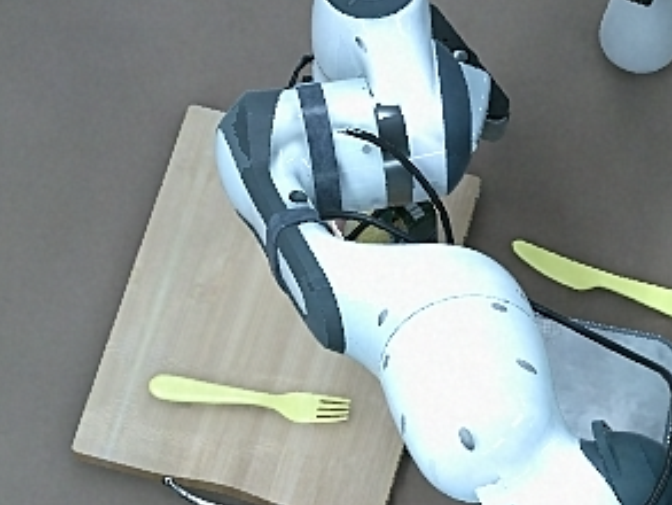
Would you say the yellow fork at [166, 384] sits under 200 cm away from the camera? nope
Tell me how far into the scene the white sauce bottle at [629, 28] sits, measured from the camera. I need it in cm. ~276 cm
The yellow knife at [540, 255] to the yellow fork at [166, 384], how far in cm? ~33 cm
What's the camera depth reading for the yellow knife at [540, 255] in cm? ~272 cm
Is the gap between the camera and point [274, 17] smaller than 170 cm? nope
